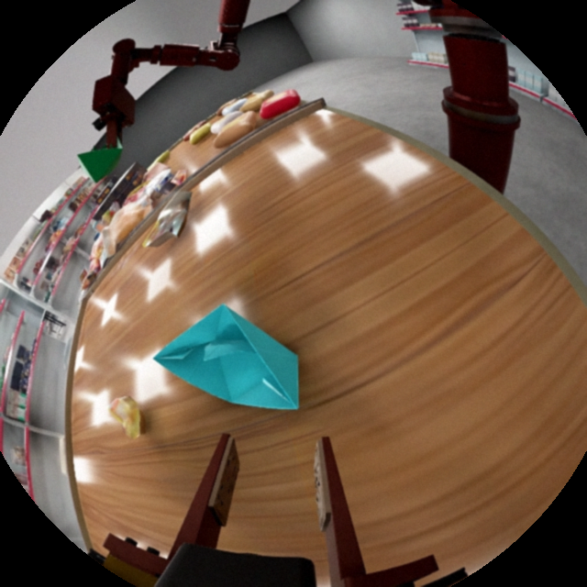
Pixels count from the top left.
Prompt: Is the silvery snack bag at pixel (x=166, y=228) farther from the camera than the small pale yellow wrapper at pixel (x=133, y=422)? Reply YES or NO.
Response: YES

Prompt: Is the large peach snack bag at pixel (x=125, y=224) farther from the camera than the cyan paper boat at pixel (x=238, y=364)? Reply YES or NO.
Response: YES

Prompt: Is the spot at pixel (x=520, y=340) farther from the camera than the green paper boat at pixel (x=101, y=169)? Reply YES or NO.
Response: NO

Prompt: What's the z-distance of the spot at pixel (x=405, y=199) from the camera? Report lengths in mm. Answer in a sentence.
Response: Measured from the camera, the spot at pixel (x=405, y=199) is 232 mm away.

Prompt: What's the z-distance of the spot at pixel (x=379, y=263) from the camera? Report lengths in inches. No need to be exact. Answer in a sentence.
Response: The range from the camera to the spot at pixel (x=379, y=263) is 8 in.

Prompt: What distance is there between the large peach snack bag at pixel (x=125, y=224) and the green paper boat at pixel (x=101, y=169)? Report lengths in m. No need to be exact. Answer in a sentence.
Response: The Euclidean distance from the large peach snack bag at pixel (x=125, y=224) to the green paper boat at pixel (x=101, y=169) measures 0.43 m.

